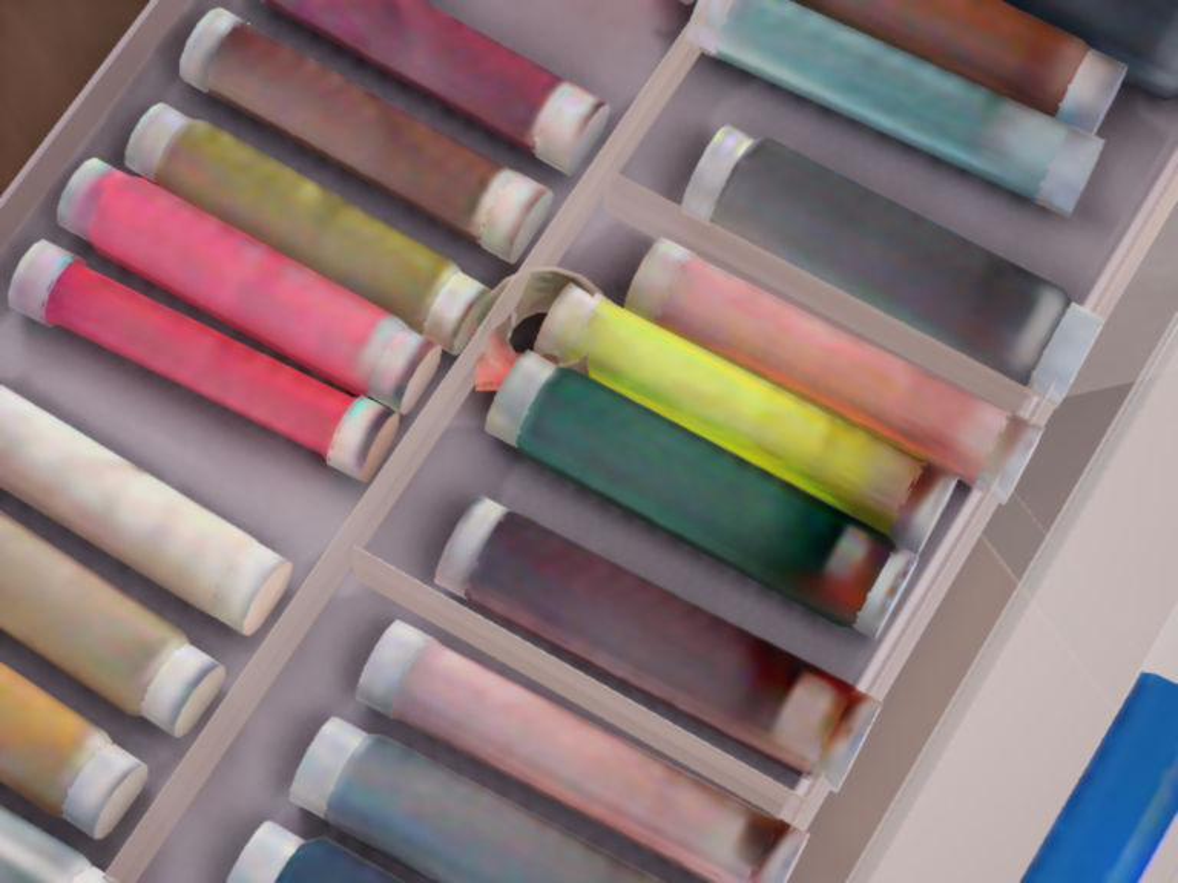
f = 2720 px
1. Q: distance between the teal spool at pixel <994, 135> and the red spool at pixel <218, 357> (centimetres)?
approx. 12.6 cm
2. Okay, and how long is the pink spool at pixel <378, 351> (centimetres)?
approx. 6.5 cm
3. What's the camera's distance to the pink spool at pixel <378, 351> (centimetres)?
approx. 41.4 cm
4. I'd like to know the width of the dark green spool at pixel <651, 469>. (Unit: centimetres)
approx. 1.5 cm
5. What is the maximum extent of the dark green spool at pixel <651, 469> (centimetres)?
approx. 6.7 cm
